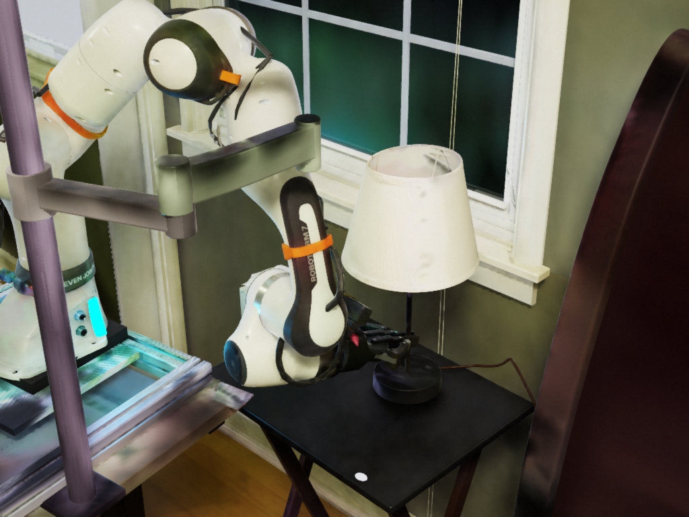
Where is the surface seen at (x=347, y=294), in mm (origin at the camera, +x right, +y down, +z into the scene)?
(5, 57, 1540)

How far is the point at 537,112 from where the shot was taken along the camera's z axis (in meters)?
1.59

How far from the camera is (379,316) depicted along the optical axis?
2073 millimetres

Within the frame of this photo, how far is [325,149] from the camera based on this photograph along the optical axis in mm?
2069

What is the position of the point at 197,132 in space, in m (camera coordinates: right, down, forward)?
(-0.345, -0.296, 2.294)

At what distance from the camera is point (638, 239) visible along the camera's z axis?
130.9 cm

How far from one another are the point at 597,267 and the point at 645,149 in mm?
169

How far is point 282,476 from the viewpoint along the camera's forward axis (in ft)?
8.19

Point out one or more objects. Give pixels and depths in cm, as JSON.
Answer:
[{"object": "table lamp", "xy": [431, 222], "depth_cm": 150.4}, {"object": "lamp cord", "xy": [472, 365], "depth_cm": 174.5}]

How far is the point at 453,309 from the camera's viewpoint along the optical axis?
191.1cm

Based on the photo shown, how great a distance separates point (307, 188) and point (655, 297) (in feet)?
1.61

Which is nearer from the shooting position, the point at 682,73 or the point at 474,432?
the point at 682,73

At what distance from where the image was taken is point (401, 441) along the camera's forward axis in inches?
62.29

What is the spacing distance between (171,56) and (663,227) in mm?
683

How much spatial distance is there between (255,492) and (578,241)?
1181mm

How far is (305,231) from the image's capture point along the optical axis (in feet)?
4.46

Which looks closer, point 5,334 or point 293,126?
point 293,126

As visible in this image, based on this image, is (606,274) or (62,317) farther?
(606,274)
